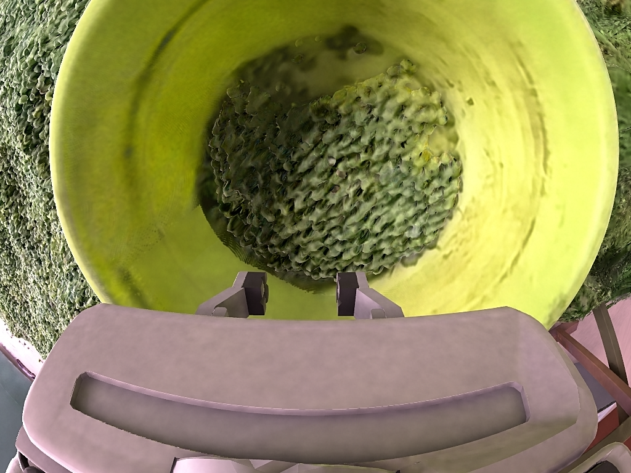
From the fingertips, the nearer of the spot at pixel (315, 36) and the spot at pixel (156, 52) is the spot at pixel (156, 52).
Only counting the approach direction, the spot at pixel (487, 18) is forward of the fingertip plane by 3.0 inches.
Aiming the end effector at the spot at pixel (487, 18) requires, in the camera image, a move up.
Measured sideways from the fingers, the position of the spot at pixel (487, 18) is 5.8 inches to the right.
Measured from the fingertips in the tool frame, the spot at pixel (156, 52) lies 4.8 inches to the left, 6.0 inches up and 3.3 inches forward.
